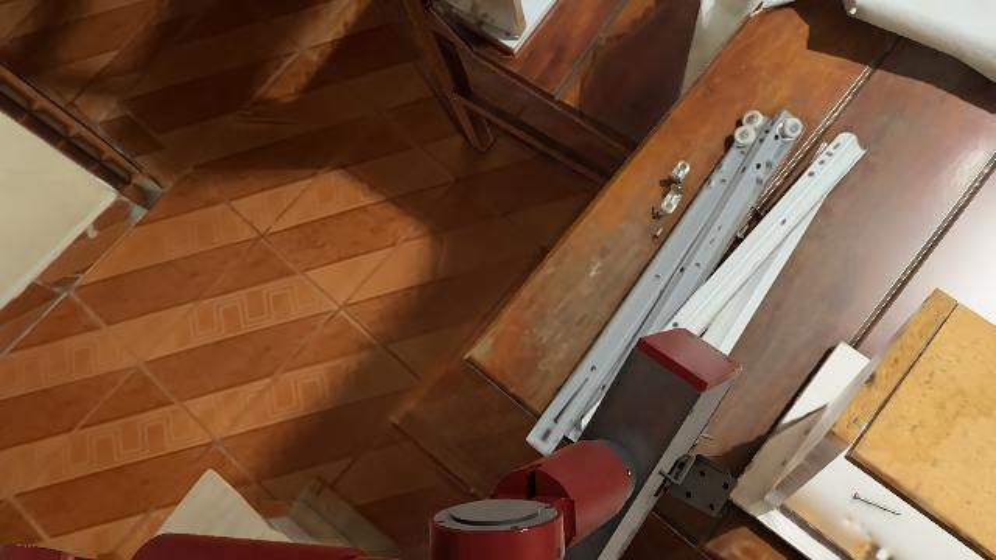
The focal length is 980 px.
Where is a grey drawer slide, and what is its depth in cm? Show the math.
Position in the image: (557, 414)
Endpoints: (537, 450), (763, 115)
Span in pixels = √((763 - 537)² + (450 - 115)²) = 404 px
Actual span ≈ 35.8 cm
Depth = focal length · actual span / span in pixels = 980 · 35.8 / 404 = 86.8 cm
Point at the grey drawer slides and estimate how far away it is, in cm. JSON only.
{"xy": [743, 206], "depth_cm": 85.5}
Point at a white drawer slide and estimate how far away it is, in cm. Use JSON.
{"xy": [816, 179], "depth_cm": 83.8}
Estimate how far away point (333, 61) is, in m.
1.843
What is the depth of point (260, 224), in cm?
177.7
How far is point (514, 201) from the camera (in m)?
1.732
